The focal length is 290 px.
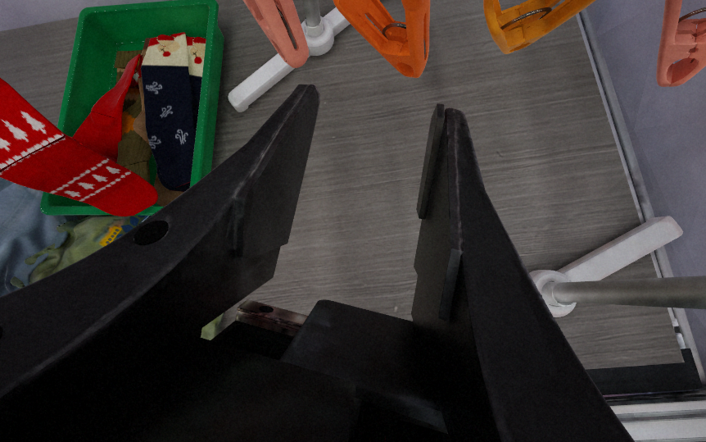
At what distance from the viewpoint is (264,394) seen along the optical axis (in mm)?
60

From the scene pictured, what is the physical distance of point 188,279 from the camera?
0.060 m

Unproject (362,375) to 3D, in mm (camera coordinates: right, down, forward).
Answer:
(2, 40, 78)

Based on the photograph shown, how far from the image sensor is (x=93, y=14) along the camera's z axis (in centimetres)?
45.8

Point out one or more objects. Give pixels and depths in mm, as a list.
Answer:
- dark blue sock (165, 125): 435 mm
- red sock (24, 137): 231 mm

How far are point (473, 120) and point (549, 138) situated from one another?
0.374 feet

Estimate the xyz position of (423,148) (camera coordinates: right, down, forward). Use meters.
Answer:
(0.109, -0.116, 0.471)

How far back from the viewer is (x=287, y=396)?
0.061 m

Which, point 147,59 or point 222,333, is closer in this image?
point 222,333

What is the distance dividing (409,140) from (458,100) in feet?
0.339

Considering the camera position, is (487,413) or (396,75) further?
(396,75)

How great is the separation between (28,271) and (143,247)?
577 millimetres

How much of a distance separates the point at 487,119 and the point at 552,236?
0.199m

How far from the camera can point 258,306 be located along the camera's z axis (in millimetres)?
115

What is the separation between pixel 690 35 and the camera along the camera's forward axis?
12.5cm

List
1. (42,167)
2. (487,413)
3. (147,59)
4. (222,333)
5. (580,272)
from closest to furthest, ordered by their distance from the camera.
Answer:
(487,413)
(222,333)
(42,167)
(580,272)
(147,59)

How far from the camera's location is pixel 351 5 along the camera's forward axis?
11.4cm

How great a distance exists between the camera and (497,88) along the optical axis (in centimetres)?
48.4
